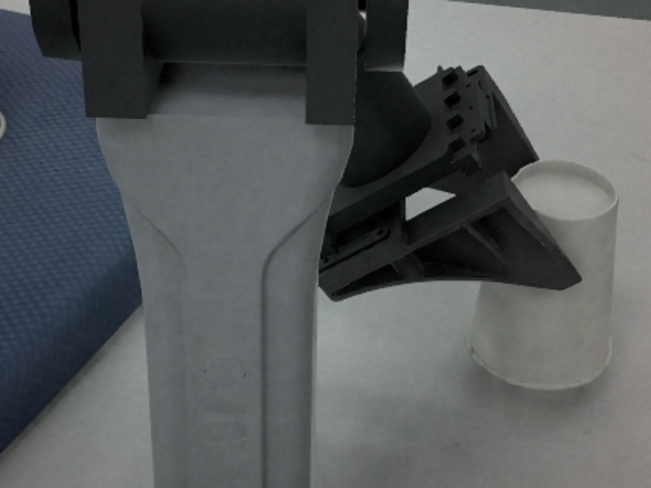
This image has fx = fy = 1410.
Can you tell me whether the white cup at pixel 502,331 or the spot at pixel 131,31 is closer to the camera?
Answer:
The closer one is the spot at pixel 131,31.
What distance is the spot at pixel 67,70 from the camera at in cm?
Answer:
Looks like 92 cm.
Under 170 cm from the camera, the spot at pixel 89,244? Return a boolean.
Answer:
true
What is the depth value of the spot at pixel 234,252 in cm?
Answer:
It's 37 cm away.
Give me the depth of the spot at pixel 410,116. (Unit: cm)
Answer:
Roughly 65 cm from the viewpoint.
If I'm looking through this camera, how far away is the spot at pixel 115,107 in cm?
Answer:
Maybe 34 cm.
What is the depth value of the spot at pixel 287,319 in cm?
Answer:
Depth: 38 cm.
